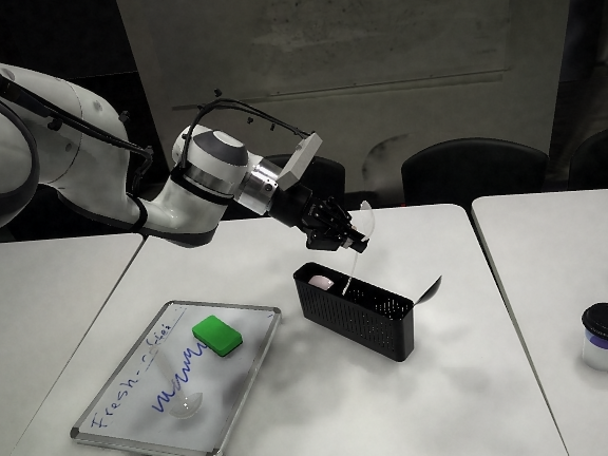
Checking: how far is the green eraser at [211, 336] from my camera right now? Roughly is fine. Use a full sentence.
The camera is separated from the green eraser at [211, 336] by 39 inches.

Checking: how far is the clear spoon at [368, 216] from my camera right now? Roughly is fine. Use a full sentence.
The camera is separated from the clear spoon at [368, 216] by 31 inches.

Checking: how far is the paper coffee cup at [599, 353] from my camera right now? Roughly is fine. Use a full sentence.
The camera is separated from the paper coffee cup at [599, 353] by 31 inches.

